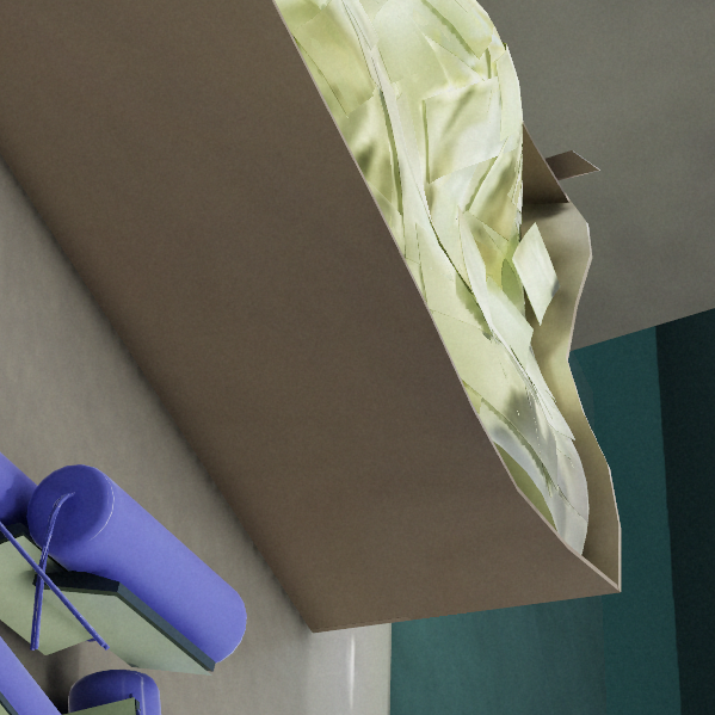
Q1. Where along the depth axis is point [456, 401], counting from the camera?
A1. Depth: 70.6 cm.

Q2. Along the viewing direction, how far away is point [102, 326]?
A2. Maybe 72.2 cm.

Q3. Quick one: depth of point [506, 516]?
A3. About 73.7 cm.

